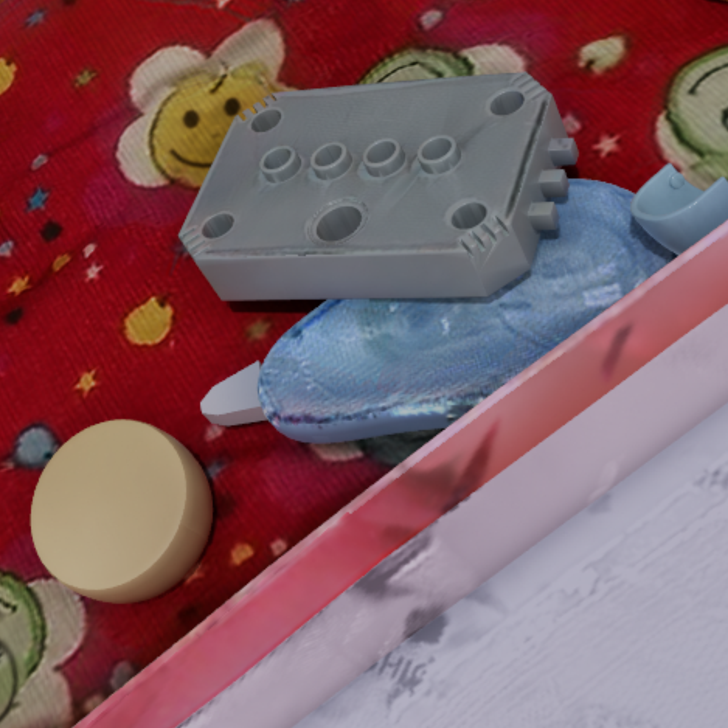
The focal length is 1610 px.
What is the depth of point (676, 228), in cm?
24.5
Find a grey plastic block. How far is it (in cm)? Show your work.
Location: (263, 214)
Edge pixels: (192, 205), (567, 180)
Span in the image = √((567 - 192)² + (205 - 180)²) = 376 px
True span ≈ 6.7 cm
Depth = focal length × true span / span in the image = 1610 × 6.7 / 376 = 28.7 cm
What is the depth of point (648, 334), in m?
0.239
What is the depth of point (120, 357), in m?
0.297
